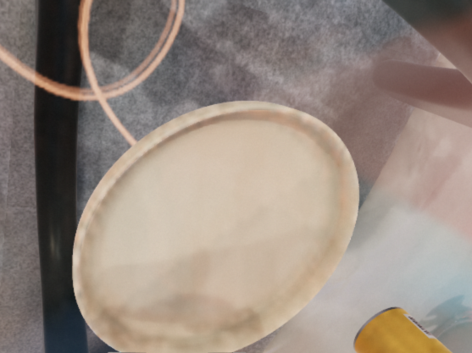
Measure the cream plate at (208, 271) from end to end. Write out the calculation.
Actual size ≈ 19.6 cm
Edges: (103, 341), (322, 122)
Size in pixels = √((322 - 103)² + (341 - 122)²) = 310 px
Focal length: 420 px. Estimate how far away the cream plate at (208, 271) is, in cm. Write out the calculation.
Depth = focal length · actual size / size in pixels = 420 · 19.6 / 310 = 26.6 cm
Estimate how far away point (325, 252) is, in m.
0.317
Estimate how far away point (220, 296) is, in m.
0.310
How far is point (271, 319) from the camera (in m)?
0.326
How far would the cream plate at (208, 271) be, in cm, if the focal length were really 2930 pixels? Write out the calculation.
Depth = focal length · actual size / size in pixels = 2930 · 19.6 / 310 = 185.3 cm
